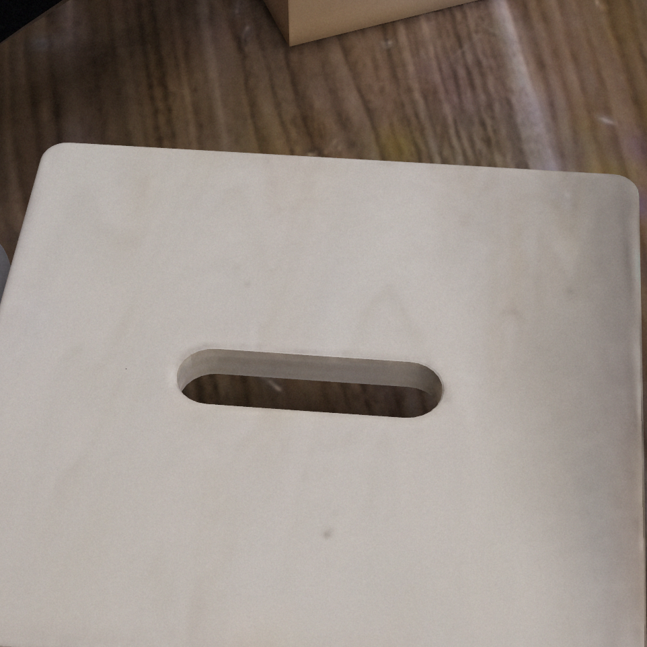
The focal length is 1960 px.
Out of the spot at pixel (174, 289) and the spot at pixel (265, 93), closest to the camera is the spot at pixel (174, 289).
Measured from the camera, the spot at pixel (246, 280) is 0.46 meters away.
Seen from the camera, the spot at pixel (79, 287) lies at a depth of 0.46 meters.
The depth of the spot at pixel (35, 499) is 0.42 meters.
